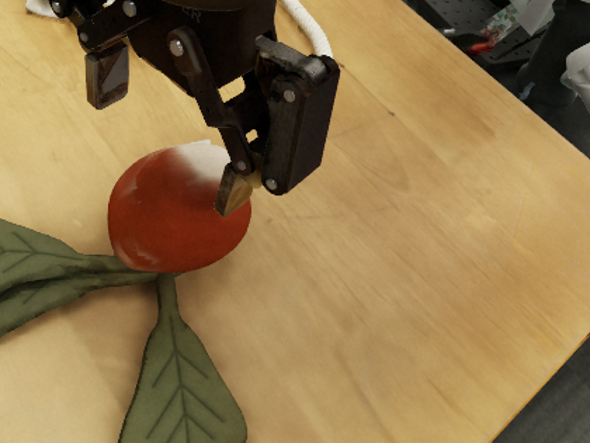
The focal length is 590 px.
In this picture, how far from the camera is the radish plush toy at (162,220)?
30.8 cm
Which one is closer to the lens, the surface at (224,400) or the surface at (139,79), in this image?
the surface at (224,400)
Estimate depth: the surface at (211,106).
24.1 cm
